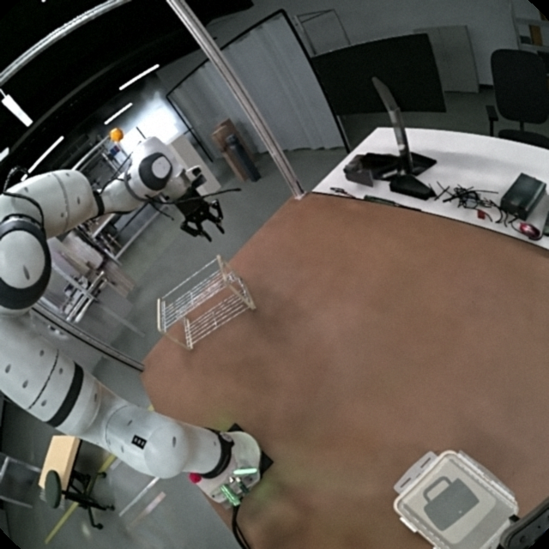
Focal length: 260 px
From the lens, the plastic storage box at <432, 503> is about 246 mm away.
The estimated depth of the computer monitor at <386, 87> from the camera is 739 mm.
The camera sees the spot at <284, 268> at a depth of 968 mm.
